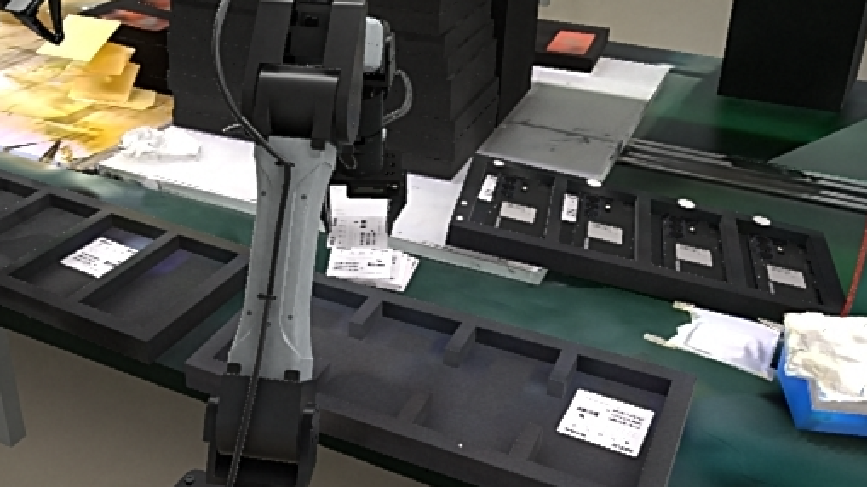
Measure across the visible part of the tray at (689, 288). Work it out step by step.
Real size ≈ 48.7 cm
Edge pixels: (458, 198), (843, 288)
Apparent size = √((843 − 458)² + (288 − 198)²) = 395 px
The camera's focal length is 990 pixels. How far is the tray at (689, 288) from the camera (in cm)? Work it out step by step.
Depth = focal length × real size ÷ apparent size = 990 × 48.7 ÷ 395 = 122.1 cm
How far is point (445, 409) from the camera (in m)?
1.001
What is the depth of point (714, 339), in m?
1.119
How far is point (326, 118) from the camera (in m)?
0.802
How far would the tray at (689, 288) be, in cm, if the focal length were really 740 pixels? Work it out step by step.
Depth = focal length × real size ÷ apparent size = 740 × 48.7 ÷ 395 = 91.2 cm
